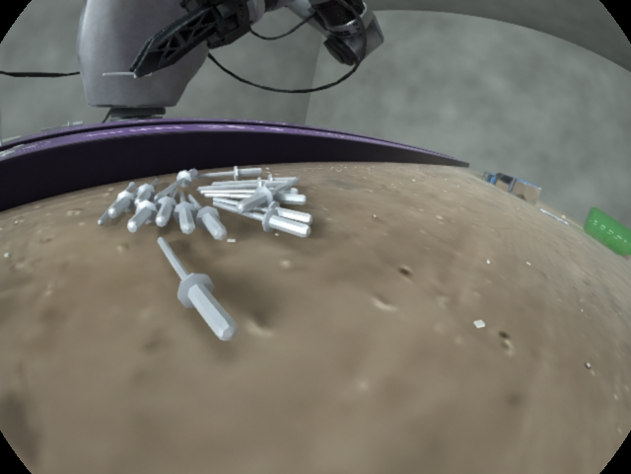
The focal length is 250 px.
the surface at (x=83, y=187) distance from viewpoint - 79 millimeters
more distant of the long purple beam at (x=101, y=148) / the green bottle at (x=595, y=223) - The green bottle
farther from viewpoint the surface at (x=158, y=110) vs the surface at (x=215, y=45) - The surface at (x=158, y=110)
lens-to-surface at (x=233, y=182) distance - 108 millimeters
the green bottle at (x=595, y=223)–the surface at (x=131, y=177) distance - 720 millimeters
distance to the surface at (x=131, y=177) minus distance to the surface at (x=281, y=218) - 23 millimeters
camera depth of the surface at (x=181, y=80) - 255 millimeters
